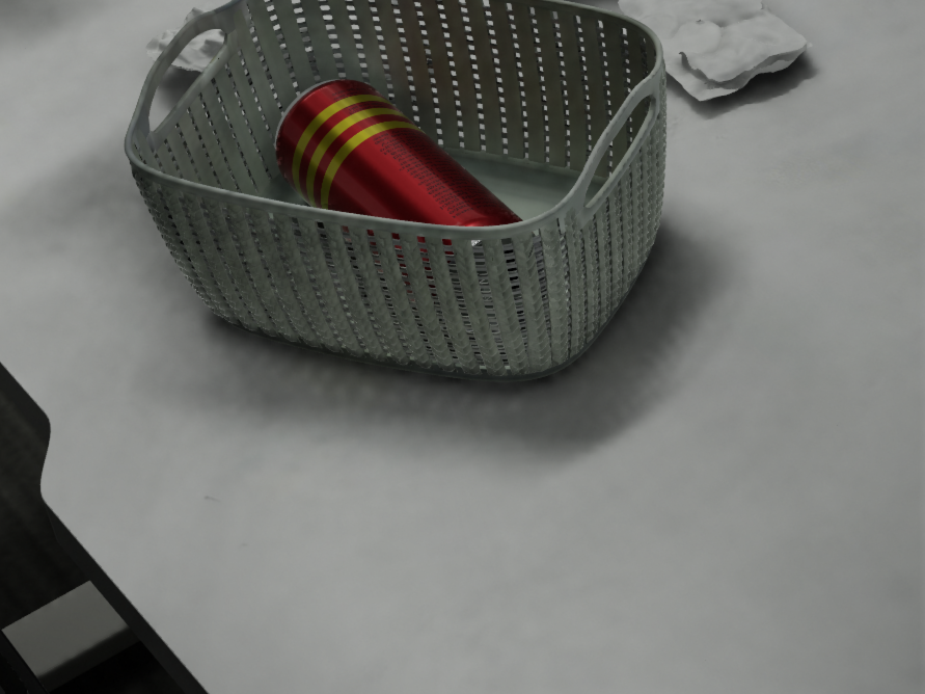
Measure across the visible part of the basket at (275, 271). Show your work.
Physical size ≈ 22.7 cm
Edge pixels: (127, 129), (661, 211)
Size in the image = √((661 − 127)² + (211 − 129)²) = 540 px
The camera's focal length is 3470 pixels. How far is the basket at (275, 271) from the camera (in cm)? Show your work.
Depth = focal length × physical size ÷ size in the image = 3470 × 22.7 ÷ 540 = 145.9 cm
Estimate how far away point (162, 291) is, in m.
1.520
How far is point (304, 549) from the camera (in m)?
1.374
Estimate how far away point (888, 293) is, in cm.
142.7
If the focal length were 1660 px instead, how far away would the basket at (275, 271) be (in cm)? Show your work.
Depth = focal length × physical size ÷ size in the image = 1660 × 22.7 ÷ 540 = 69.8 cm
